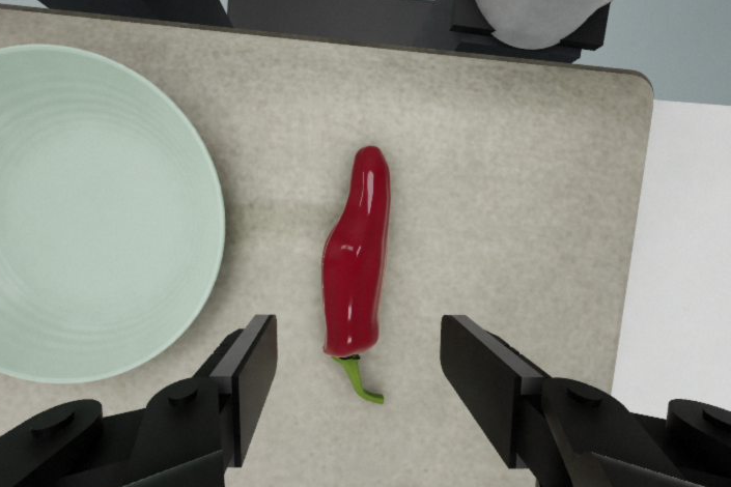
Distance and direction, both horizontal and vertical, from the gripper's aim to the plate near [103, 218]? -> Lining up the fingers on the plate near [103, 218] means moving them 16.6 cm to the left and 4.1 cm up.
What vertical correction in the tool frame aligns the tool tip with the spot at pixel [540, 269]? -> The TCP, moving up or down in the tool frame to center on the spot at pixel [540, 269], needs to go 0.3 cm up.
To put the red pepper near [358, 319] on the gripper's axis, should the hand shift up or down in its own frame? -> For pointing at the red pepper near [358, 319], the required vertical shift in gripper coordinates is down.
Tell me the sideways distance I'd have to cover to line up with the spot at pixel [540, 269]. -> To line the gripper up with the spot at pixel [540, 269], it needs to move 14.3 cm to the right.
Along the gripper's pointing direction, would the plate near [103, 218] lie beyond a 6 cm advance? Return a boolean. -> true
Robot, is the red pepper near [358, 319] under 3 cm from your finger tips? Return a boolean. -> false
